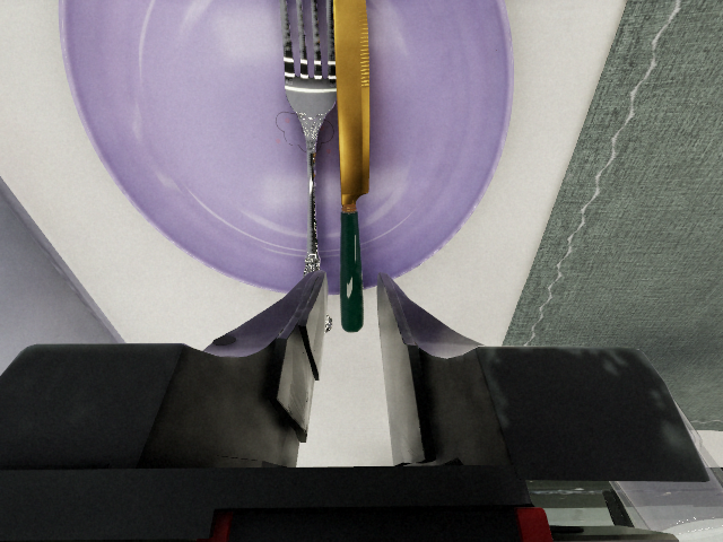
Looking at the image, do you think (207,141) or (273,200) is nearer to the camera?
(207,141)

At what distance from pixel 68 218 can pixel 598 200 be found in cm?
34.0

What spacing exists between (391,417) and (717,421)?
0.49 meters

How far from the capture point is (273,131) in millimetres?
175

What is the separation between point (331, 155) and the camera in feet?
0.60

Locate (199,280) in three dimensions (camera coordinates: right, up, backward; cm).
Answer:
(-12.3, -0.7, -24.4)

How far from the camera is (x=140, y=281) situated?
0.803ft

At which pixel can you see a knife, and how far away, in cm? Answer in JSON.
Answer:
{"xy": [350, 119], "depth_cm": 15.7}

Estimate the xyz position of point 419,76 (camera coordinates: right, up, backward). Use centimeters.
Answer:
(2.9, 9.6, -15.9)

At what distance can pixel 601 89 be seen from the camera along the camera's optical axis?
6.47 inches

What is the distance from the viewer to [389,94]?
164 mm

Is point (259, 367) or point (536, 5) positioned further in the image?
point (536, 5)

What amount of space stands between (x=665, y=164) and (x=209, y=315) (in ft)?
1.08

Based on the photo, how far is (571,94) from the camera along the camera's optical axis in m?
0.17

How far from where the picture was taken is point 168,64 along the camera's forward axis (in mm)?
156

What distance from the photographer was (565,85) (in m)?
0.17

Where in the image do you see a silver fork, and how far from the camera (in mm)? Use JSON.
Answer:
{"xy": [313, 101], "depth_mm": 162}

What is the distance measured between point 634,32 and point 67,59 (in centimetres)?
25.1

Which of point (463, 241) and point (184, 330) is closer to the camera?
point (463, 241)
